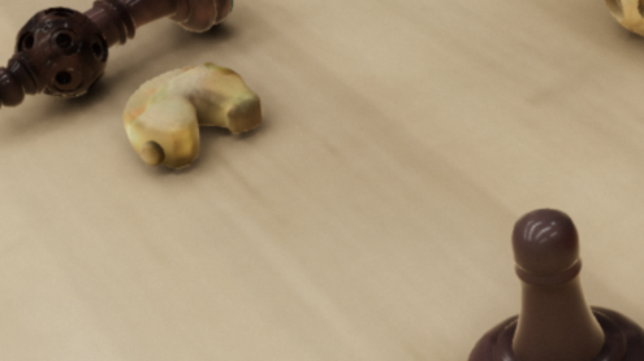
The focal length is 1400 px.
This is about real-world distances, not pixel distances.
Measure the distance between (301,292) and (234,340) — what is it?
0.055ft

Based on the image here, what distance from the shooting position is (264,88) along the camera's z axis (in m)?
0.331

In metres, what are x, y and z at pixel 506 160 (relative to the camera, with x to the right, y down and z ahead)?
(0.038, -0.004, 0.288)

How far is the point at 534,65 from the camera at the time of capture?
1.044 feet

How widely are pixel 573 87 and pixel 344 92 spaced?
0.053 m

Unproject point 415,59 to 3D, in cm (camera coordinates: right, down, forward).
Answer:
(2.2, -2.9, 33.0)

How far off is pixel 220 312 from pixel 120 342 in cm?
1.9

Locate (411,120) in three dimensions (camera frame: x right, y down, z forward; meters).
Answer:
(0.020, -0.013, 0.308)

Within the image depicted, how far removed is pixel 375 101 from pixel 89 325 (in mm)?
88

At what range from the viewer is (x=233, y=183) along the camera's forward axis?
299 mm

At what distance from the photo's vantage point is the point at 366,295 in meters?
0.259

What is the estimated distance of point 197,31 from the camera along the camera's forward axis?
1.179ft

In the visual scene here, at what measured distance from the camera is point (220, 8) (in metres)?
0.351

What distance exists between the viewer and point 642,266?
0.824 feet

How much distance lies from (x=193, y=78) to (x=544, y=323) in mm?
132

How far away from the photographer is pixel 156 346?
0.846 ft

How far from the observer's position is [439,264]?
0.263 metres
